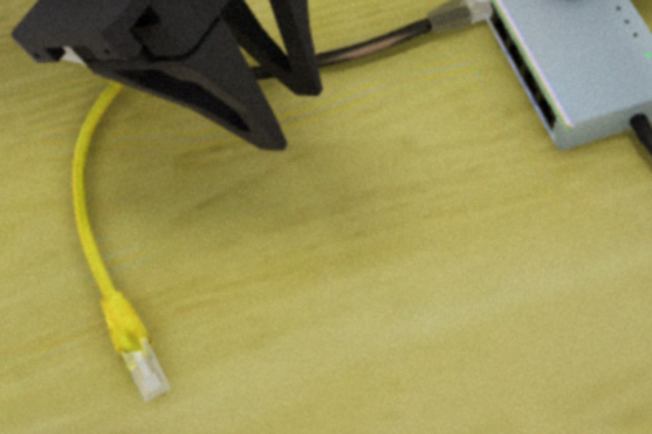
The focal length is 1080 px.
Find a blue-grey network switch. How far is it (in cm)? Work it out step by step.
Position in the image: (598, 53)
Endpoints: (514, 71), (633, 5)
Size in pixels = sqrt((633 - 514)^2 + (71 - 5)^2) = 136 px
Real size ≈ 6.2 cm
Depth = focal length * real size / size in pixels = 1080 * 6.2 / 136 = 49.2 cm
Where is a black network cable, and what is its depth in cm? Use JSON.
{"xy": [383, 43], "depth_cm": 51.3}
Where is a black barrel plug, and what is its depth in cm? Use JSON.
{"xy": [642, 130], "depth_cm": 47.7}
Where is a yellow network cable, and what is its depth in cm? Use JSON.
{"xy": [81, 141], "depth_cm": 49.3}
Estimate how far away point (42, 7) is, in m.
0.39
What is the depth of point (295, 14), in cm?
40.1
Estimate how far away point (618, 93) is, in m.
0.48
